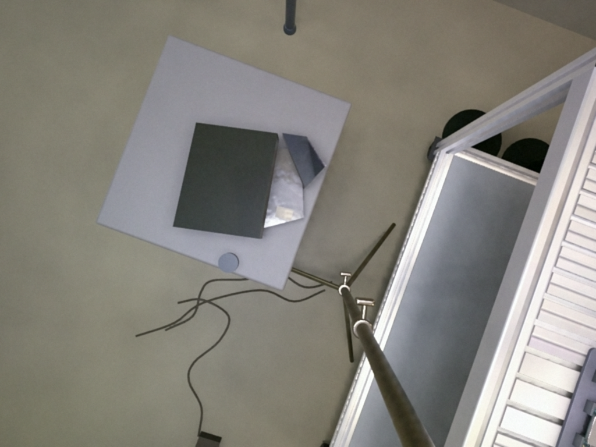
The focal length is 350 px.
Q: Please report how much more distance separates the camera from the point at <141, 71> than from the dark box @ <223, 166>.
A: about 16.3 inches
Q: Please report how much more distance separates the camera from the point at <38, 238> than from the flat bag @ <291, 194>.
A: about 13.5 inches
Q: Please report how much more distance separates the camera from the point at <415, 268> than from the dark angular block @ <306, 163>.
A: about 9.8 inches
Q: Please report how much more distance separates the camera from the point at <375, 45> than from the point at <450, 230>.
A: about 6.4 inches
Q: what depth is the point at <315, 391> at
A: about 44.6 inches
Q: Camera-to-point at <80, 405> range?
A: about 43.7 inches
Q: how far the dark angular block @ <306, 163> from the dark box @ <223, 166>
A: about 7.0 inches
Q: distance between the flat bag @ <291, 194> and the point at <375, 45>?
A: about 28.3 inches
